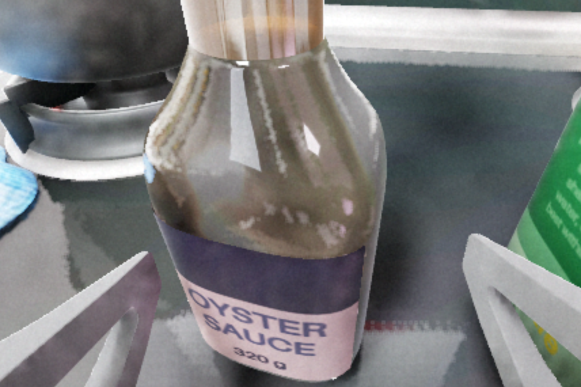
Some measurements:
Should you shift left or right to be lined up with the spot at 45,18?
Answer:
Left, no doubt.
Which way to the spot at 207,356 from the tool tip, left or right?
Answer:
It's left for the spot at 207,356.
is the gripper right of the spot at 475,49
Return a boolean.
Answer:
False
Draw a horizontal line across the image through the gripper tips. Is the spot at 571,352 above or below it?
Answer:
In the image, the spot at 571,352 is below the gripper tips.
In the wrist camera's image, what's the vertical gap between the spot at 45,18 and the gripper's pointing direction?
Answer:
55 mm up in the tool frame.
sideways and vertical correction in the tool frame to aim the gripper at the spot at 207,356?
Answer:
Move 46 mm left and 68 mm down.
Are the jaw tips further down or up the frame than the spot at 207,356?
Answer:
The jaw tips are further up in the frame.
